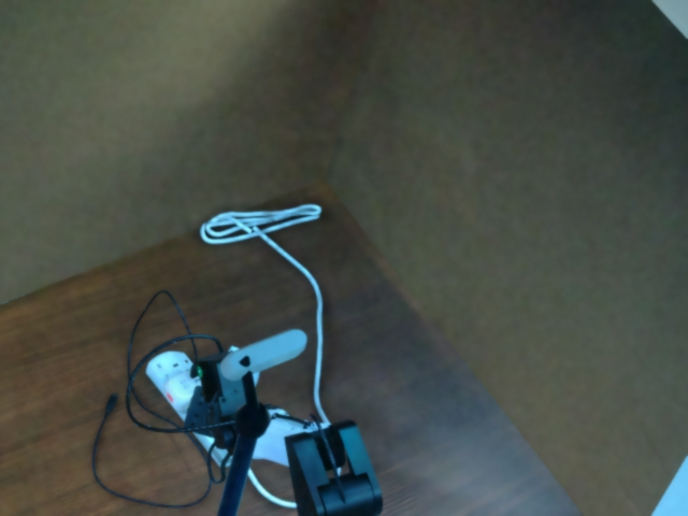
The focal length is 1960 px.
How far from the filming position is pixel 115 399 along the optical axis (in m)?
2.934

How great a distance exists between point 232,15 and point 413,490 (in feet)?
2.495

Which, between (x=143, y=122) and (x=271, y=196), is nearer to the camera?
(x=143, y=122)

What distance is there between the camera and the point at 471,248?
3.022 metres

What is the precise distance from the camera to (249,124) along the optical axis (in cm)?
305.9

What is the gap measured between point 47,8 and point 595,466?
3.480 ft

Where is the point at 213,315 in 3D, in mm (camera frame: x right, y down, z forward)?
(-206, 91, 3082)

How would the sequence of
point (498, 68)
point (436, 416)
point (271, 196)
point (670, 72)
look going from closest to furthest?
point (670, 72) → point (498, 68) → point (436, 416) → point (271, 196)

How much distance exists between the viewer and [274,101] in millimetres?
3055

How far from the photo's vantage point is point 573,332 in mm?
2875

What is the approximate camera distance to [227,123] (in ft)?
9.905

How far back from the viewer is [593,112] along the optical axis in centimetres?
268.2

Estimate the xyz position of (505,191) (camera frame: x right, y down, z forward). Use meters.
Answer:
(0.240, -0.098, 2.906)

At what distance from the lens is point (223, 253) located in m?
3.167

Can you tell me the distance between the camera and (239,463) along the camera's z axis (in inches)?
77.36

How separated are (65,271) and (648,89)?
991 mm

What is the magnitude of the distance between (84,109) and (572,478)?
0.927m

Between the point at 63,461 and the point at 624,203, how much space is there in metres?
0.891

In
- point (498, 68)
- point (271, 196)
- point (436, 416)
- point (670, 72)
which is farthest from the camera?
point (271, 196)

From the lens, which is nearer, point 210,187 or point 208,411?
point 208,411

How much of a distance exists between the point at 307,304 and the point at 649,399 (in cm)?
62.3

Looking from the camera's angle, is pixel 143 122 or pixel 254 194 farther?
pixel 254 194

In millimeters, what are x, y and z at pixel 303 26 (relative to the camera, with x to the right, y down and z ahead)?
(-61, -349, 2954)
